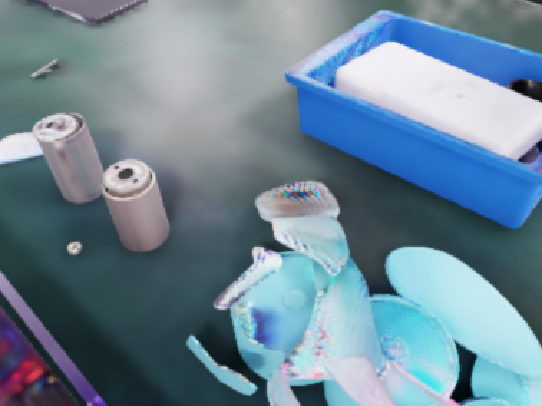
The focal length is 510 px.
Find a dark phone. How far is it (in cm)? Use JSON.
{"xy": [81, 3], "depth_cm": 58.8}
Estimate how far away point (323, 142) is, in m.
0.407
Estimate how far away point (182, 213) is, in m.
0.353
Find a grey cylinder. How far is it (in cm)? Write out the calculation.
Location: (134, 210)
Edge pixels: (113, 219), (163, 205)
Size in the image = sqrt((163 - 113)^2 + (219 - 205)^2) = 52 px
Real size: about 3.0 cm
Distance = focal length * real size / size in the image = 510 * 3.0 / 52 = 29.4 cm
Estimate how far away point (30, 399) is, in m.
0.208
